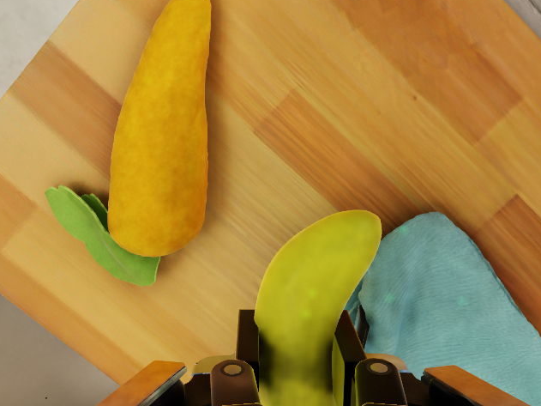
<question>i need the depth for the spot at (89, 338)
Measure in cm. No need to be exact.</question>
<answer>26 centimetres.</answer>
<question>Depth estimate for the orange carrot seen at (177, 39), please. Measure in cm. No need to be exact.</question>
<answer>20 centimetres.</answer>
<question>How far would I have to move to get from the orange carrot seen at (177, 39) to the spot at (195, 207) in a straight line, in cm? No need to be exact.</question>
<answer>6 centimetres.</answer>
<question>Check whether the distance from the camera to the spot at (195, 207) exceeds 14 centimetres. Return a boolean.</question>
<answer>True</answer>
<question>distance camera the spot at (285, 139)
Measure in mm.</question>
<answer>239 millimetres.</answer>
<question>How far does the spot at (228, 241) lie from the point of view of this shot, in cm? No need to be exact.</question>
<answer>25 centimetres.</answer>
